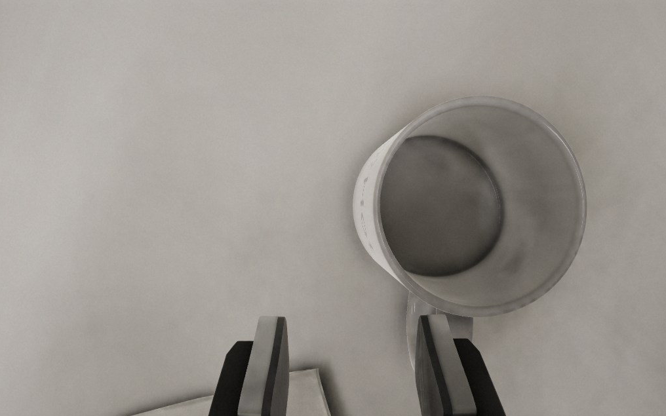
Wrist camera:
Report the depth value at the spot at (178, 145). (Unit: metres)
About 0.29 metres
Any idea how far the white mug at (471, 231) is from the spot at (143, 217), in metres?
About 0.18 metres
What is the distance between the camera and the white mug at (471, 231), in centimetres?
About 29 centimetres
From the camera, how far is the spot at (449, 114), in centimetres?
About 22 centimetres
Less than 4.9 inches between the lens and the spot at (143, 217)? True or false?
False
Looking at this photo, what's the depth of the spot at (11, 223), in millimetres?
About 295 millimetres
